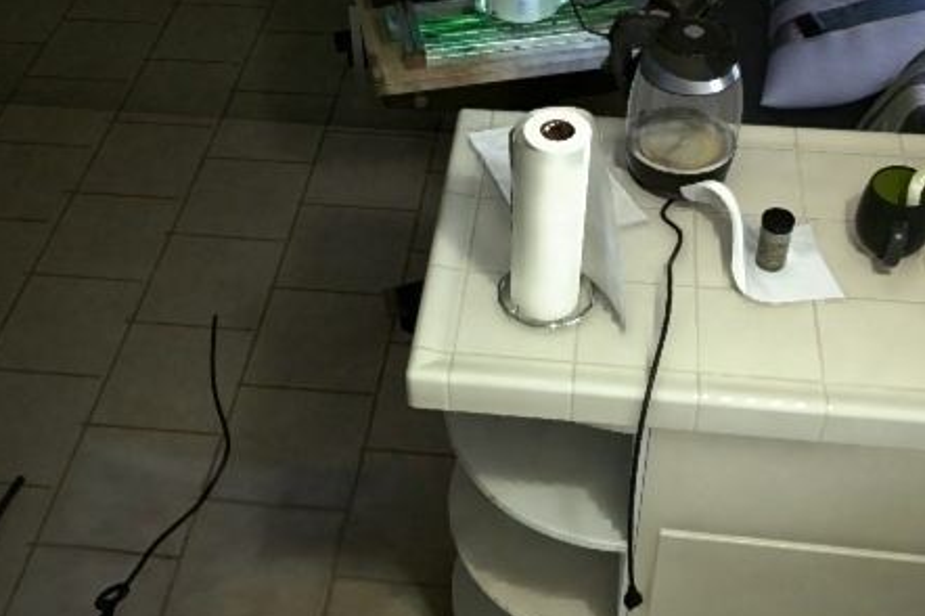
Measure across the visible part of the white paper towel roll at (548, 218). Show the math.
True size ~ 13.0 cm
Edges: (512, 218), (615, 218)
Size in pixels = 615 - 512 = 103 px
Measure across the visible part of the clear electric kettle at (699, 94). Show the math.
True size ~ 15.8 cm
Edges: (628, 106), (742, 87)
Size in pixels = sqrt((742 - 628)**2 + (106 - 87)**2) = 116 px
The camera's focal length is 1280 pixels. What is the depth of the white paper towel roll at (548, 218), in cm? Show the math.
Depth = focal length * true size / size in pixels = 1280 * 13.0 / 103 = 161.6 cm
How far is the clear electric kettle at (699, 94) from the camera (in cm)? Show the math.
Depth = focal length * true size / size in pixels = 1280 * 15.8 / 116 = 174.3 cm
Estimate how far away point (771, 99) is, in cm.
276.3
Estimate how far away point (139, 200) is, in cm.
331.1
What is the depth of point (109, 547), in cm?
252.3
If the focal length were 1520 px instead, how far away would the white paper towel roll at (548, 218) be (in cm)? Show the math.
Depth = focal length * true size / size in pixels = 1520 * 13.0 / 103 = 191.8 cm
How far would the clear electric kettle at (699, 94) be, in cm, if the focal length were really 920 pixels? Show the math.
Depth = focal length * true size / size in pixels = 920 * 15.8 / 116 = 125.3 cm
